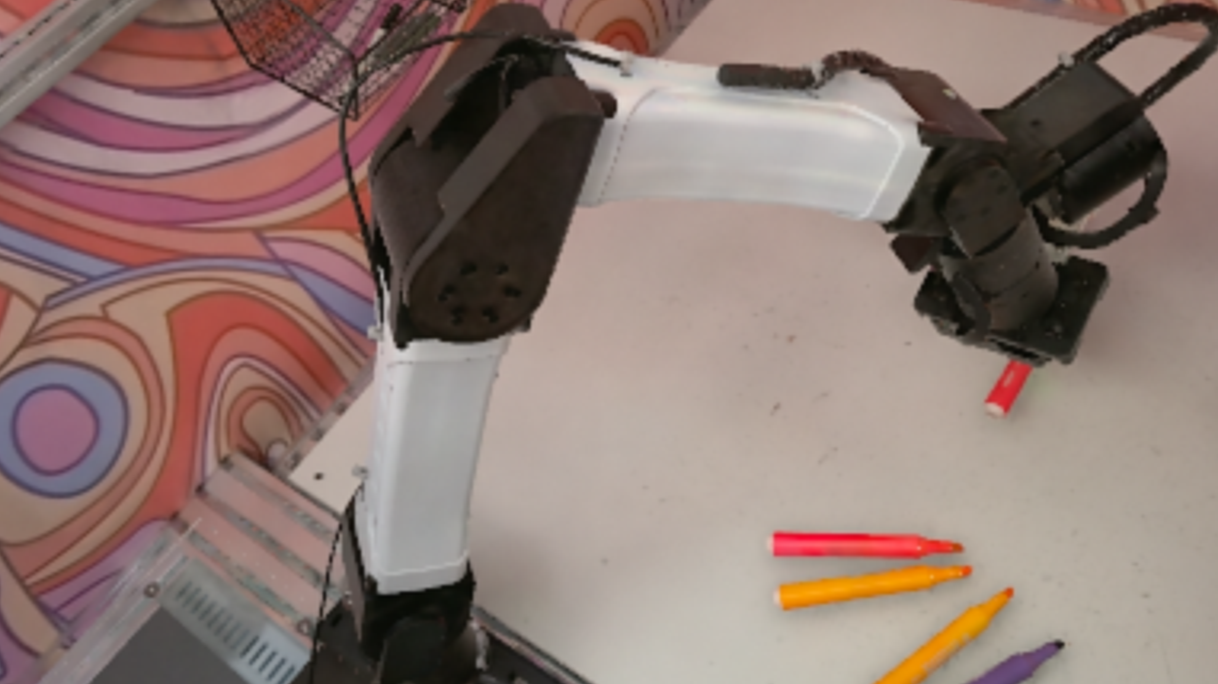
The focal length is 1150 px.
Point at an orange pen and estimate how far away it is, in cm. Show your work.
Position in the image: (947, 573)
Endpoints: (774, 598), (971, 571)
Size in pixels = √((971 - 774)² + (598 - 571)²) = 199 px
True size ≈ 12.2 cm
Depth = focal length × true size / size in pixels = 1150 × 12.2 / 199 = 70.5 cm
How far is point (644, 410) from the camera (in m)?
0.869
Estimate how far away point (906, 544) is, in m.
0.723
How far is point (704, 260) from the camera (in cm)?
94.9
